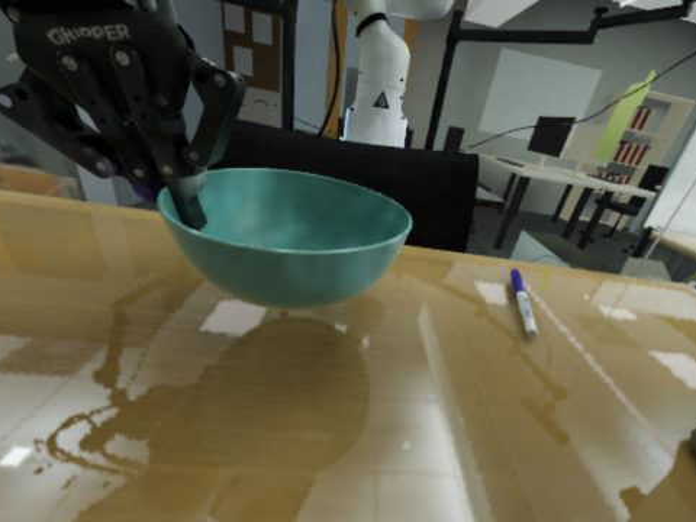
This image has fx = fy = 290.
- Camera-to-spot at 351,147 range? (Unit: m)
= 0.505
- What's the range from the camera to the spot at 161,181? (Unit: m)
= 0.207
- From where this photo was taken, how far away is the spot at 326,151? (Unit: m)
= 0.495
